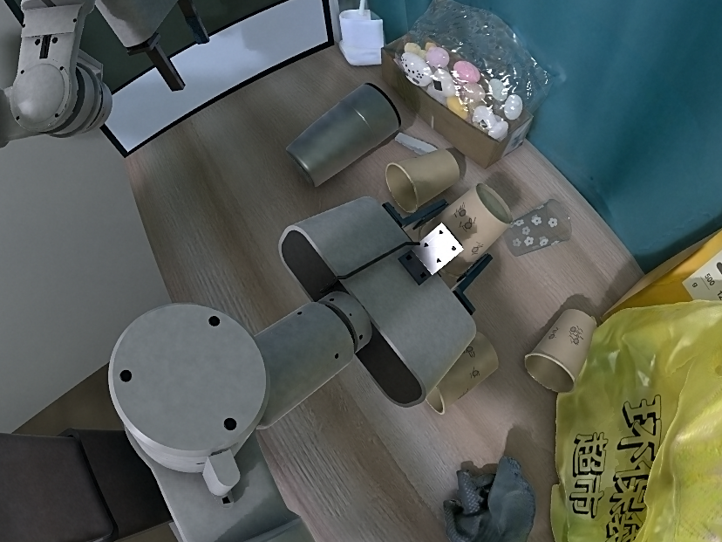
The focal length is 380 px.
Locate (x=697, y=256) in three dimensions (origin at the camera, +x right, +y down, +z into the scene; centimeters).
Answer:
(35.2, -1.4, 29.2)

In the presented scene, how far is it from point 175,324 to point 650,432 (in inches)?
16.37

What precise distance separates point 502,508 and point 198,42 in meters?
0.722

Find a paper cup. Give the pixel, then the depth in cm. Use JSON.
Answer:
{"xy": [578, 328], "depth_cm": 39.4}

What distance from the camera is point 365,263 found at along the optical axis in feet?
0.928

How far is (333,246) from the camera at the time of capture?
0.276m

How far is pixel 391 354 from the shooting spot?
26.3 cm

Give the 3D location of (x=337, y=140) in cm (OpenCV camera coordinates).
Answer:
(-3.1, -17.6, 49.4)

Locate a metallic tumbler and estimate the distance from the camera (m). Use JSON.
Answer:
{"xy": [352, 123], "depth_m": 0.494}

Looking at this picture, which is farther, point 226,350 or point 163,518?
point 163,518

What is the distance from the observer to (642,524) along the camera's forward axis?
24.1 centimetres

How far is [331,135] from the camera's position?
1.615 feet

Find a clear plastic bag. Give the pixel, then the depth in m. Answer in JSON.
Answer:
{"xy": [468, 47], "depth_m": 0.461}

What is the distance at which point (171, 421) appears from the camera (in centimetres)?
10.8

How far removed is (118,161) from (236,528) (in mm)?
773

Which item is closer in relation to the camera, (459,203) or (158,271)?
(459,203)

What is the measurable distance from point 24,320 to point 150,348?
110.8 centimetres

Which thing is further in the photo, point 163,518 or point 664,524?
point 163,518

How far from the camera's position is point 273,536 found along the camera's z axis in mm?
124

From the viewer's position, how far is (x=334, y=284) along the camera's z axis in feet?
0.895

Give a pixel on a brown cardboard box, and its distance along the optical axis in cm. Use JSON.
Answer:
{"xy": [445, 120], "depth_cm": 53.4}
